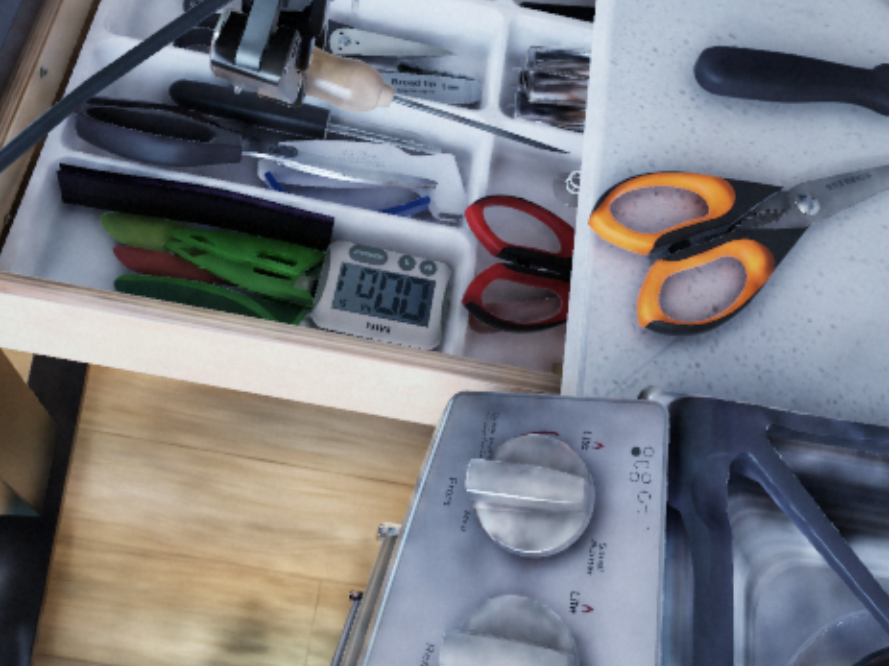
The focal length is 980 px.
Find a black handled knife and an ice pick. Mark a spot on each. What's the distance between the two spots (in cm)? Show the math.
Black handled knife: at (816, 77), depth ≈ 57.4 cm
Ice pick: at (346, 91), depth ≈ 46.5 cm
Difference in the image plane ≈ 26.3 cm
Depth difference = 57.4 − 46.5 = 10.9 cm
Total distance = √(difference in the image plane² + depth difference²) = √(26.3² + 10.9²) = 28.5 cm
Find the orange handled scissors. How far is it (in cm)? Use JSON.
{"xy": [828, 202], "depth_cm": 55.0}
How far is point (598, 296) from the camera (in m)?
0.509
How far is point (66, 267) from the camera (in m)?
0.626
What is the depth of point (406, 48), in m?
0.723
